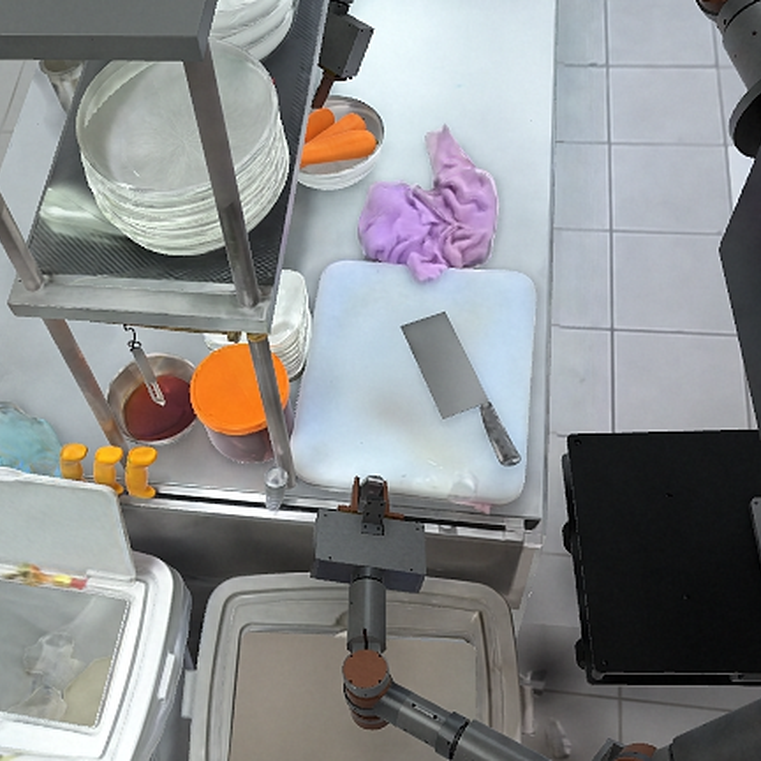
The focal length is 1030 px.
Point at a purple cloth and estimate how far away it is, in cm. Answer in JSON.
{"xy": [450, 215], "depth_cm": 173.6}
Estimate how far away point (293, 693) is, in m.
1.56
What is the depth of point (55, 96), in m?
2.05
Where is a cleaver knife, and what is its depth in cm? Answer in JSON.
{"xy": [450, 381], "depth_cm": 158.2}
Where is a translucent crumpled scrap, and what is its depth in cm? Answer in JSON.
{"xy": [55, 673], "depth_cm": 192.8}
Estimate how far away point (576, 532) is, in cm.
203.9
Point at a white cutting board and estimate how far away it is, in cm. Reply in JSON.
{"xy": [346, 404], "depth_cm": 159.6}
